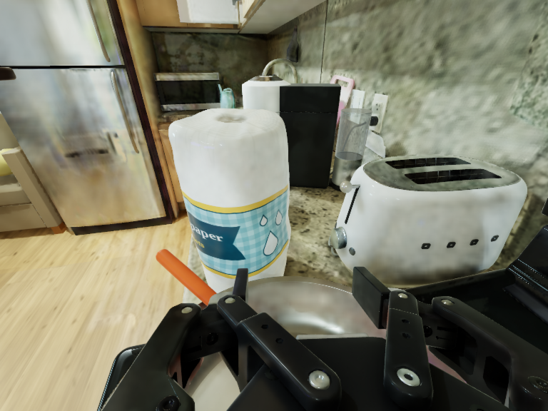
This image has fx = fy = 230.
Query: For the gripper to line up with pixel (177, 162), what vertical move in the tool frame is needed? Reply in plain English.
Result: 8.4 centimeters up.
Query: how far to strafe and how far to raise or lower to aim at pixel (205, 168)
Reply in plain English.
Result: Move 8.9 centimeters to the left and 7.6 centimeters up to align with pixel (205, 168).
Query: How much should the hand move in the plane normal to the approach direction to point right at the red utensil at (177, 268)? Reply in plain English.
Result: Aligning the claw with the red utensil at (177, 268) in the end effector's frame takes 12.5 centimeters to the left and 4.0 centimeters down.
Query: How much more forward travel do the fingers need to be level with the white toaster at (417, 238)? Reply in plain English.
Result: Estimated 16.3 centimeters.
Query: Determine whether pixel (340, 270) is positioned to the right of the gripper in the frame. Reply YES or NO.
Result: YES.
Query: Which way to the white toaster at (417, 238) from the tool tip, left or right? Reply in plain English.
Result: The answer is right.
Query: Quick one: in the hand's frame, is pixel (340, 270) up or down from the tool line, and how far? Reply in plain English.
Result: In the gripper's frame, the vertical correction needed to align with pixel (340, 270) is 12.1 centimeters down.
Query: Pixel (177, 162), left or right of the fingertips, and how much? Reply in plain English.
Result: My estimate is 12.6 centimeters to the left.
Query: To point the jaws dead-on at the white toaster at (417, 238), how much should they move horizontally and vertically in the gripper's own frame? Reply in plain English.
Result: In the gripper's own frame, pointing the fingers straight at the white toaster at (417, 238) calls for a shift of 20.5 centimeters to the right and 2.6 centimeters down.
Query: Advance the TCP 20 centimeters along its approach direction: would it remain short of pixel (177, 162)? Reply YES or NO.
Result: NO.
